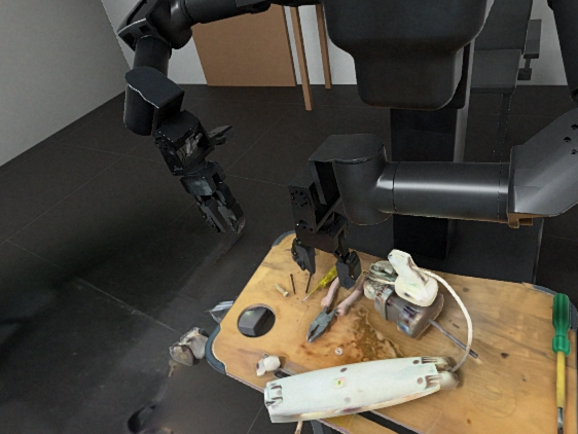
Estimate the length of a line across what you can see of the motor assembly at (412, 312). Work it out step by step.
True size: about 10.2 cm
Endpoints: (398, 328), (438, 286)
Apparent size = sqrt((438 - 398)^2 + (328 - 286)^2) = 58 px
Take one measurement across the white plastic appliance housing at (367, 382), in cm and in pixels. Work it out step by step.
True size: about 29.5 cm
Endpoints: (269, 412), (448, 359)
Apparent size = sqrt((448 - 269)^2 + (412 - 359)^2) = 187 px
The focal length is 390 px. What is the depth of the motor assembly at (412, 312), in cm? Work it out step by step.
Distance = focal length * true size / apparent size = 390 * 10.2 / 58 = 68.6 cm
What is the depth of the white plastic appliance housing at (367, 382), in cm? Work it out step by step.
Distance = focal length * true size / apparent size = 390 * 29.5 / 187 = 61.5 cm
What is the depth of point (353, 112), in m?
2.519
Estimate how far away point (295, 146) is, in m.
2.335
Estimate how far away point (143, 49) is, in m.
0.827
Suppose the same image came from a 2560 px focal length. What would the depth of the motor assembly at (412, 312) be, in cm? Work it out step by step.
Distance = focal length * true size / apparent size = 2560 * 10.2 / 58 = 450.2 cm
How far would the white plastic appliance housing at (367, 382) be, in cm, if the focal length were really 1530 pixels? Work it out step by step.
Distance = focal length * true size / apparent size = 1530 * 29.5 / 187 = 241.4 cm
